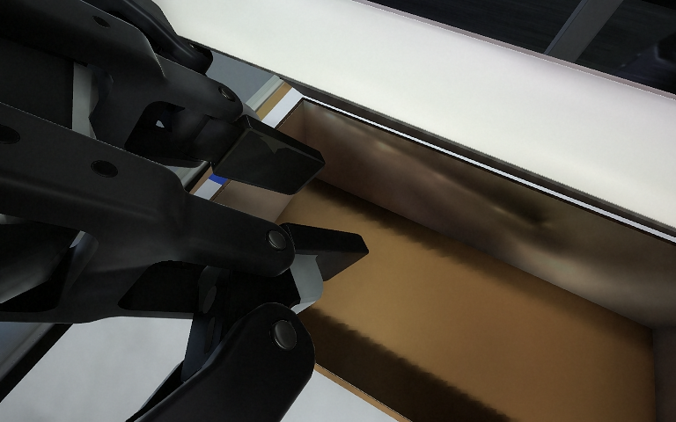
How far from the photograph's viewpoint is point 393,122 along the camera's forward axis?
21.4 centimetres

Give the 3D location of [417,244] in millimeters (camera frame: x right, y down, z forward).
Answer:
(92, 39, 328)

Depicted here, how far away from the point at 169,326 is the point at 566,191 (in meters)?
0.359

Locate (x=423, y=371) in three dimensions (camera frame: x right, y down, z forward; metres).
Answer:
(0.080, 0.149, 0.264)

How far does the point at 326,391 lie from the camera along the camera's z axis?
25.6 centimetres

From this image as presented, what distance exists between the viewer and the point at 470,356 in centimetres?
27.2

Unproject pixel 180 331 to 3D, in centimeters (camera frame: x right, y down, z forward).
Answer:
(-15.4, 11.8, 27.7)

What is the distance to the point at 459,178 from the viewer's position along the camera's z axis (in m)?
0.256

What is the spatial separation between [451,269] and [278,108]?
335 millimetres

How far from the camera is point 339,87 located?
0.224 feet

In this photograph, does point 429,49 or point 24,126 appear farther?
point 429,49

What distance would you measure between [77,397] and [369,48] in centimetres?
35.9

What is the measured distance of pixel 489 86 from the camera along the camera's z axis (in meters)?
0.062

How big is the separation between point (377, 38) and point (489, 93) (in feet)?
0.095

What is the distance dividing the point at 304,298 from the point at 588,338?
0.357 meters

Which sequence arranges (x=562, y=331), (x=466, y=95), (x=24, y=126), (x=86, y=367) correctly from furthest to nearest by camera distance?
1. (x=562, y=331)
2. (x=86, y=367)
3. (x=466, y=95)
4. (x=24, y=126)

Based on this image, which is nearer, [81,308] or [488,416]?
[81,308]

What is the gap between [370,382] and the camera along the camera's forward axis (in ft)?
0.845

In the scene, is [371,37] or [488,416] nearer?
[371,37]

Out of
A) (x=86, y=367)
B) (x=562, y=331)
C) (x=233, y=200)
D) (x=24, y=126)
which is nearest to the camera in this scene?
(x=24, y=126)

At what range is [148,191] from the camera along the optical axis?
0.039 metres

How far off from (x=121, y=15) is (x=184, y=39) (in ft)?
0.060

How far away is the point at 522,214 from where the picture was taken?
0.254 meters
